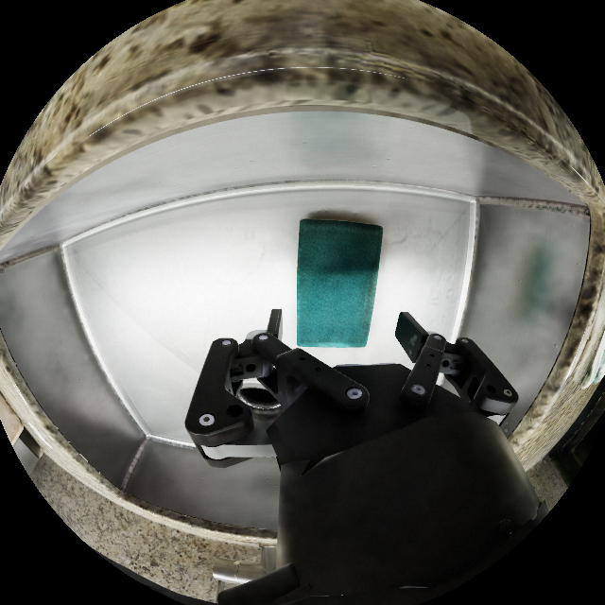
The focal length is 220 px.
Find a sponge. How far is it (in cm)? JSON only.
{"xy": [324, 294], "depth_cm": 19.3}
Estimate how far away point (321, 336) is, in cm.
21.0
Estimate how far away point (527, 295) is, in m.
0.121
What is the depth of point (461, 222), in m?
0.183
